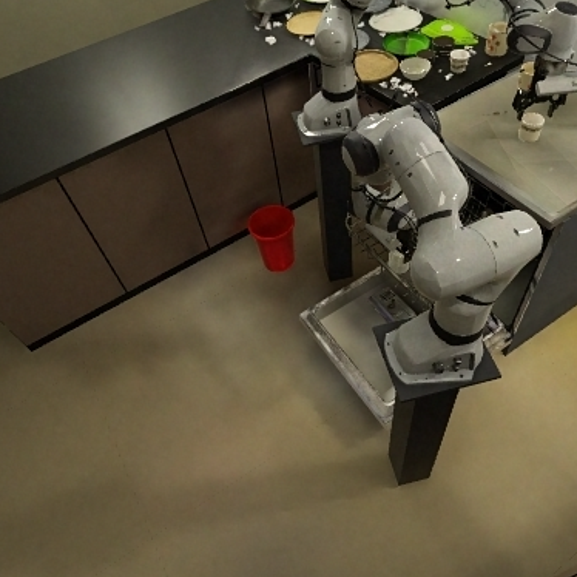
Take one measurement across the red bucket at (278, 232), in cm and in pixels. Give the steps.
True size: about 32.3 cm
Opposite edges: (271, 205), (271, 271)
Apparent size = 271 - 205 = 66 px
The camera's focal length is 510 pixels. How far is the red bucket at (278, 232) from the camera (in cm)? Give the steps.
Distance = focal length * true size / apparent size = 510 * 32.3 / 66 = 249.6 cm
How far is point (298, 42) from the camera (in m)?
2.199
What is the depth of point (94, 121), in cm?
198.1
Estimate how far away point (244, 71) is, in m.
2.093
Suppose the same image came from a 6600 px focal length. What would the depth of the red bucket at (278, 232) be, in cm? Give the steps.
Distance = focal length * true size / apparent size = 6600 * 32.3 / 66 = 3230.0 cm
